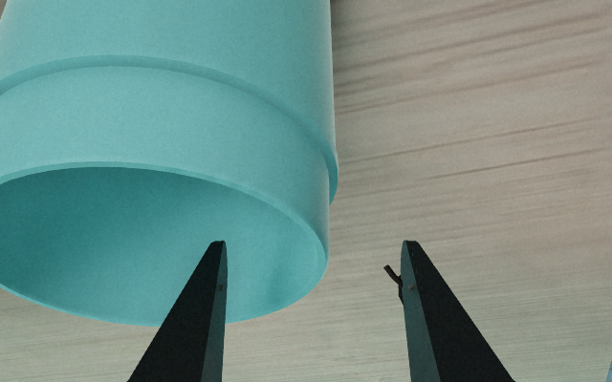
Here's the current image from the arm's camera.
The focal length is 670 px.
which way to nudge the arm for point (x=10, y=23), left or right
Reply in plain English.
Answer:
Relative to the end effector, point (x=10, y=23) falls on the left.
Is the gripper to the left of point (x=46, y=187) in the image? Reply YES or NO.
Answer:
NO
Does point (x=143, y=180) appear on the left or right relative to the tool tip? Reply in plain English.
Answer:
Horizontally, point (x=143, y=180) is offset from the gripper to the left.
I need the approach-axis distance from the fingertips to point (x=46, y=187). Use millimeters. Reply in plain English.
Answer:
The approach depth from the fingertips to point (x=46, y=187) is about 17 millimeters.
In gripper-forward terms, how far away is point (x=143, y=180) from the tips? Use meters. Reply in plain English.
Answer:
Projected onto the approach axis, the distance from the fingertips to point (x=143, y=180) comes to 0.029 meters.
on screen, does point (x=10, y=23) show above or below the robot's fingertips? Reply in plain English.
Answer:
Point (x=10, y=23) appears above the robot's fingertips in the camera image.
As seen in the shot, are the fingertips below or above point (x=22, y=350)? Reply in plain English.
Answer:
The fingertips appear above point (x=22, y=350) in the shot.
